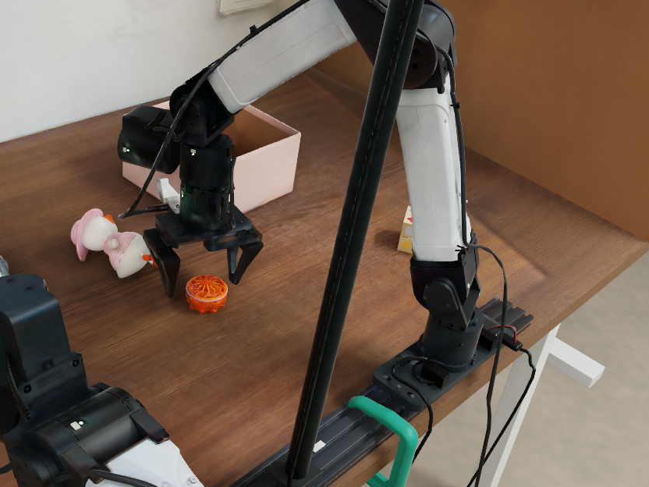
Operator: From the camera's point of view, is pixel (x=437, y=154) more than 80 inches away?
Robot: No
Operator: From the camera's point of view, is the mast cable at (x=356, y=204) more than 10 inches away?
Robot: Yes
Operator: From the camera's point of view, is the orange round slotted toy at (x=203, y=286) more than 70 inches away?
Robot: No
Operator: From the camera's point of view, is pixel (x=383, y=185) more than 110 inches away?
Robot: No
